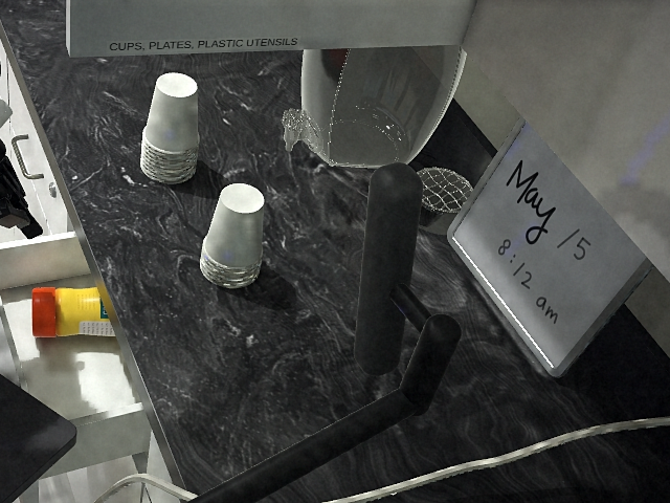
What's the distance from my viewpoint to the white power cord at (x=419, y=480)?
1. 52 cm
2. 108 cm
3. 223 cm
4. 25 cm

2. 108 cm

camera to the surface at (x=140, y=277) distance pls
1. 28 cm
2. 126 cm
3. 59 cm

2. 126 cm

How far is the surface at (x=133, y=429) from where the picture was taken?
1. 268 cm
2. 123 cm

2. 123 cm

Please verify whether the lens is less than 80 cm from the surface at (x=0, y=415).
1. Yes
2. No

2. No

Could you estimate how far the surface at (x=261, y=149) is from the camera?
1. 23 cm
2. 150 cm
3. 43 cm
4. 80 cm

2. 150 cm

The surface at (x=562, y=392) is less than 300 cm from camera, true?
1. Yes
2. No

1. Yes

